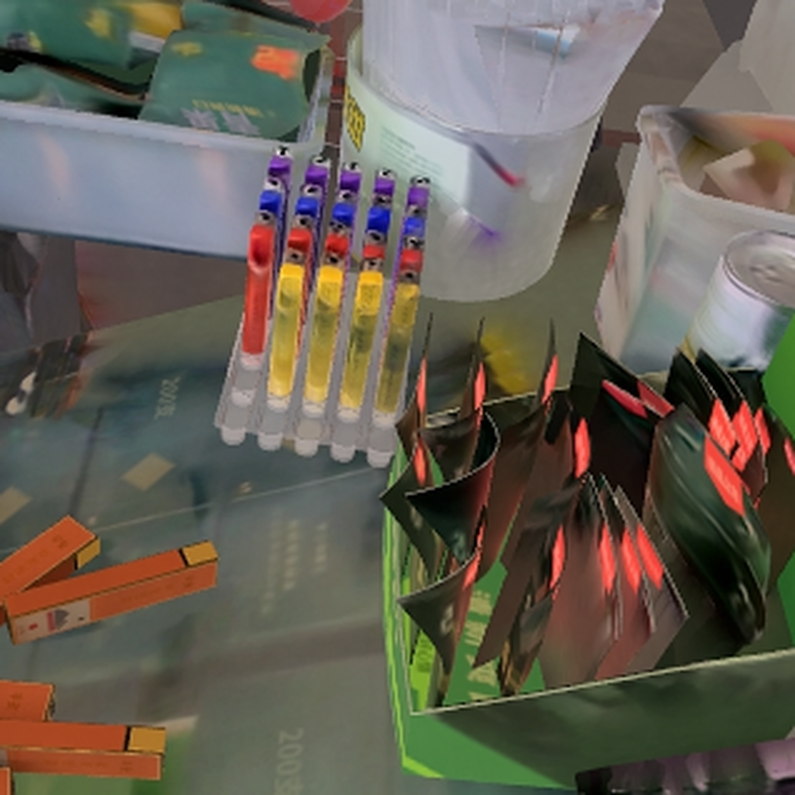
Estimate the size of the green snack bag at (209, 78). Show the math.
Actual span ≈ 7.2 cm
Edge pixels: (155, 71), (304, 92)
Span in pixels = √((304 - 155)² + (92 - 71)²) = 150 px
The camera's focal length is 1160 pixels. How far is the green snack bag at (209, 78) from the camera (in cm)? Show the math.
Distance = focal length × actual span / span in pixels = 1160 × 7.2 / 150 = 55.7 cm
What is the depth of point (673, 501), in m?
0.41
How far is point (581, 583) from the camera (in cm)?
41.2
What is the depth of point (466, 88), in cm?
53.9
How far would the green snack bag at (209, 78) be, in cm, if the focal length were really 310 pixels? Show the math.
Distance = focal length × actual span / span in pixels = 310 × 7.2 / 150 = 14.9 cm
